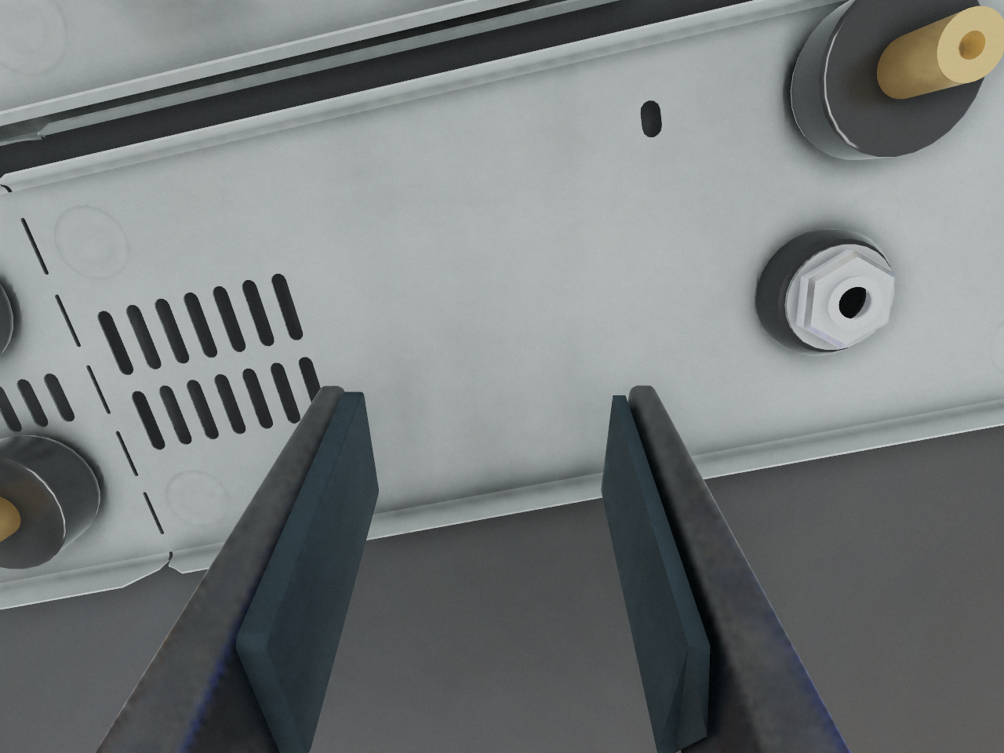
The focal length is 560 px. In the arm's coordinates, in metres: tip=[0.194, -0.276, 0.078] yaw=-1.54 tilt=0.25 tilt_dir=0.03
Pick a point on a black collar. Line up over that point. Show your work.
Black collar: pixel (821, 272)
Spot straight below the gripper: (493, 361)
Offset right in the picture ≈ 0.072 m
Offset up in the picture ≈ 0.023 m
Picture right, in the arm's axes = (cos(yaw), sin(yaw)) = (cos(-1.54), sin(-1.54)) = (0.031, -1.000)
Picture up, in the arm's axes = (-sin(yaw), cos(yaw)) = (1.000, 0.031)
Move = offset right × picture right + offset up × picture up = 0.072 × (0.031, -1.000) + 0.023 × (1.000, 0.031) = (0.025, -0.071) m
New position = tip + move = (0.194, -0.276) + (0.025, -0.071) = (0.219, -0.347) m
Length of the move = √(0.025² + (-0.071)²) = 0.075 m
Lined up already (within 0.02 m)? 0.075 ≥ 0.02, so no
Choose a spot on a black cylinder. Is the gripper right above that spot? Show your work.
Black cylinder: pixel (894, 66)
Spot straight below the gripper: (493, 361)
Offset right in the picture ≈ 0.074 m
Offset up in the picture ≈ 0.062 m
Picture right, in the arm's axes = (cos(yaw), sin(yaw)) = (cos(-1.54), sin(-1.54)) = (0.031, -1.000)
Picture up, in the arm's axes = (-sin(yaw), cos(yaw)) = (1.000, 0.031)
Move = offset right × picture right + offset up × picture up = 0.074 × (0.031, -1.000) + 0.062 × (1.000, 0.031) = (0.064, -0.072) m
New position = tip + move = (0.194, -0.276) + (0.064, -0.072) = (0.258, -0.348) m
Length of the move = √(0.064² + (-0.072)²) = 0.096 m
Lined up (within 0.02 m)? 0.096 ≥ 0.02, so no
